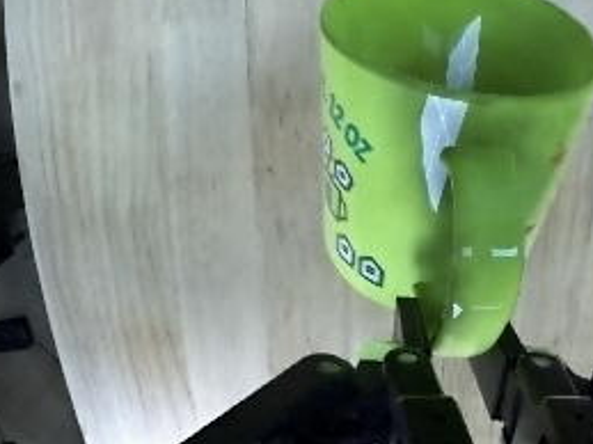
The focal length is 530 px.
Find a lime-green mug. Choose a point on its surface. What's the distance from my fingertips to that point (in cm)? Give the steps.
Where the fingertips would meet: at (444, 327), depth ≈ 17.0 cm
Lime-green mug: at (406, 129), depth ≈ 12.9 cm
Ahead = object depth - fingertip depth = 12.9 - 17.0 = -4.1 cm
Right of the fingertips ≈ -1.8 cm
Down from the fingertips ≈ -5.3 cm
Total distance = √(ahead² + right² + down²) = √((-4.1)² + (-1.8)² + (-5.3)²) = 6.9 cm
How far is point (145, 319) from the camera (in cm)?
30.6
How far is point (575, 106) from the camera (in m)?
0.122
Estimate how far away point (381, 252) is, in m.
0.172
